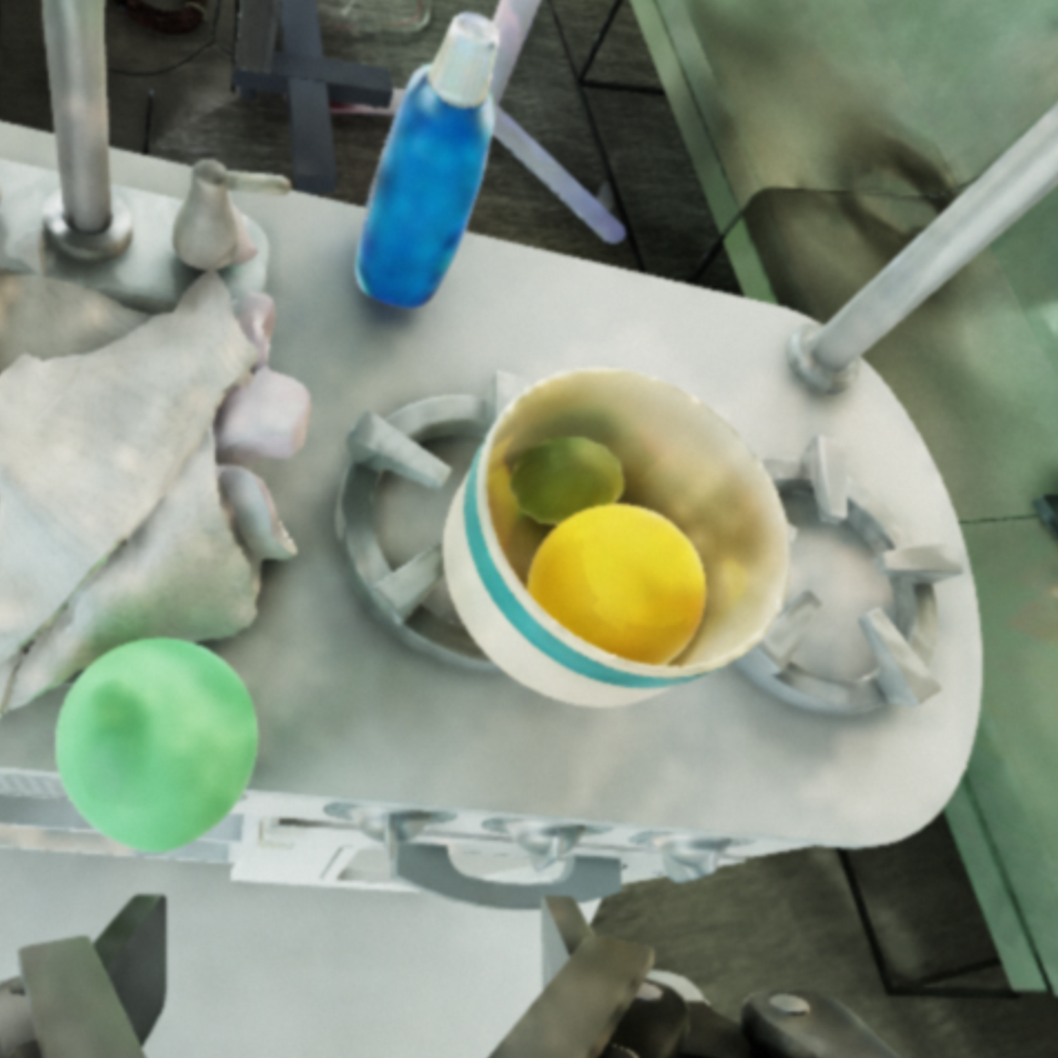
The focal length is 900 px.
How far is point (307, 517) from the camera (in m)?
0.385
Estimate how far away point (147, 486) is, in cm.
31.5
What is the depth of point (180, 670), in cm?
28.4
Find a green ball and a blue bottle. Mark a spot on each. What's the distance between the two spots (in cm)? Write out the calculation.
Green ball: pixel (145, 761), depth ≈ 27.0 cm
Blue bottle: pixel (433, 194), depth ≈ 37.5 cm
Gap in the image plane ≈ 23.6 cm
Depth gap = 37.5 − 27.0 = 10.5 cm
Distance = √(gap in the image plane² + depth gap²) = √(23.6² + 10.5²) = 25.8 cm
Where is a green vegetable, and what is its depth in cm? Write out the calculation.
Location: (591, 471)
Edges: (513, 496), (616, 458)
Apparent span = √((616 − 513)² + (496 − 458)²) = 110 px
Real span ≈ 4.3 cm
Depth = focal length × real span ÷ apparent span = 900 × 4.3 ÷ 110 = 35.2 cm
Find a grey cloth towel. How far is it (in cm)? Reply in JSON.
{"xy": [131, 431], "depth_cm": 32.5}
